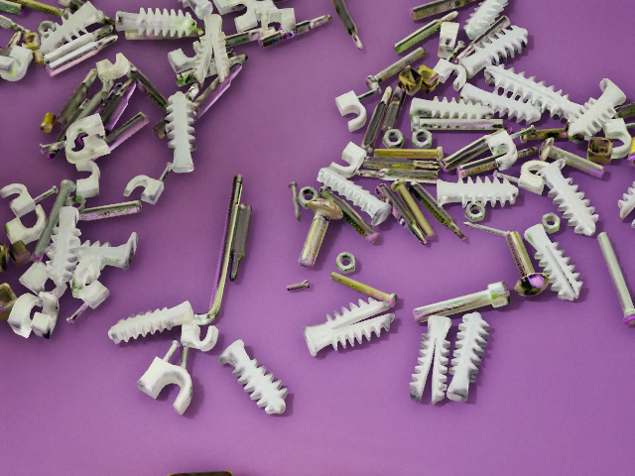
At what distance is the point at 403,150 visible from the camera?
656 millimetres

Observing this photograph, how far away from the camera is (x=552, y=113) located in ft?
2.165

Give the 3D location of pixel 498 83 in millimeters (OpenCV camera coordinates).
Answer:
(68, -58, 667)

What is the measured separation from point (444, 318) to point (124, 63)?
15.9 centimetres

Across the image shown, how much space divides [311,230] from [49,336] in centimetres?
10.0

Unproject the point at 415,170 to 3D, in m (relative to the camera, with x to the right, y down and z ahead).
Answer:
(0.036, -0.025, 0.653)

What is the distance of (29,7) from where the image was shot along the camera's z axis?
2.288 ft

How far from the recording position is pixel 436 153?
65.4 cm

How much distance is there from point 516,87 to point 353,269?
3.75 inches

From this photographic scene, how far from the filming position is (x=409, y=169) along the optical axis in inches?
25.70

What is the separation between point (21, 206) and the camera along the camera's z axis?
0.651m

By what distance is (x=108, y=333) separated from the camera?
2.056ft

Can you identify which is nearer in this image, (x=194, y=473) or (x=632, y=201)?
(x=194, y=473)

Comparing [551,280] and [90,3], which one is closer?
[551,280]

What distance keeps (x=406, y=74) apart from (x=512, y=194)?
6.3cm

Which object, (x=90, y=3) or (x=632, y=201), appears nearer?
(x=632, y=201)

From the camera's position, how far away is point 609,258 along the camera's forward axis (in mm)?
630

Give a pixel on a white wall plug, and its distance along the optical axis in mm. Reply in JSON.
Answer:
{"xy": [526, 108], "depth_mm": 659}

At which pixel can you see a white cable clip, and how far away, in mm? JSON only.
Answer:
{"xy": [42, 327], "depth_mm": 625}
